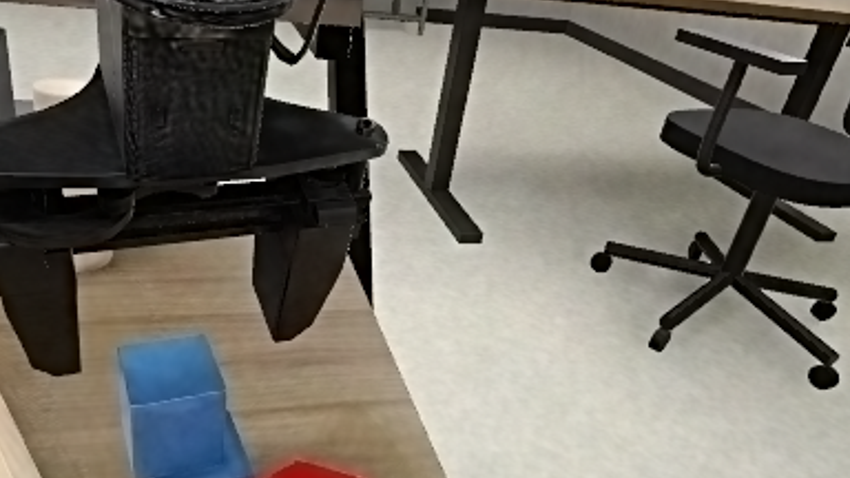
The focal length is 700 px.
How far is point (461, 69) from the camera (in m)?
2.059
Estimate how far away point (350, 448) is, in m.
0.269
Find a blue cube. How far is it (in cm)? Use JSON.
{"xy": [189, 397], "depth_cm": 19.8}
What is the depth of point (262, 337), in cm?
32.3
